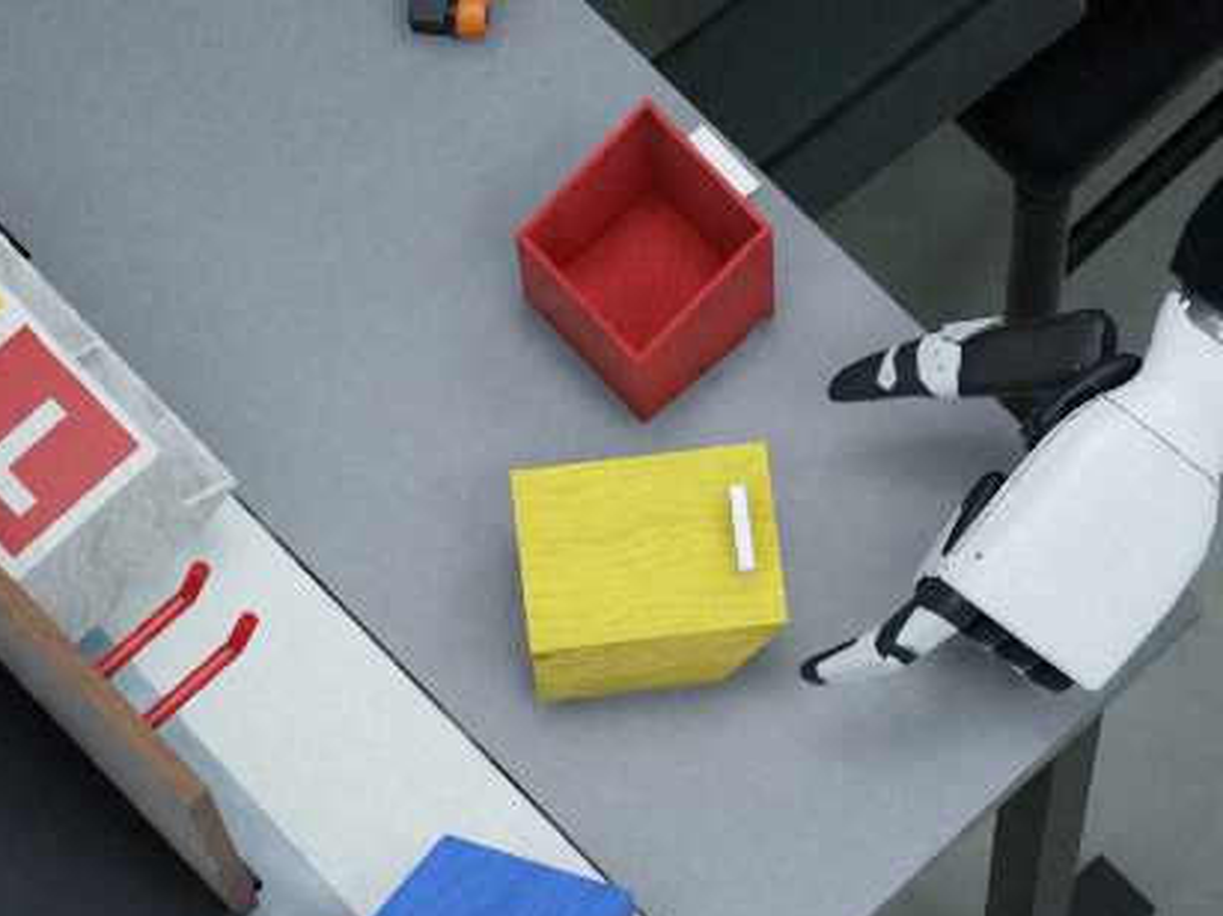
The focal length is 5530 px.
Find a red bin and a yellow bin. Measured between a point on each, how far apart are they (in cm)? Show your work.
Red bin: at (688, 289), depth ≈ 218.8 cm
Yellow bin: at (614, 587), depth ≈ 208.6 cm
Offset across the image ≈ 12.0 cm
Depth offset = 218.8 − 208.6 = 10.2 cm
Total distance = √(offset across the image² + depth offset²) = √(12.0² + 10.2²) = 15.7 cm
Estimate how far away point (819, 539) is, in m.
2.16
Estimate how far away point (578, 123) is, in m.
2.22
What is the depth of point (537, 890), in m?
2.05
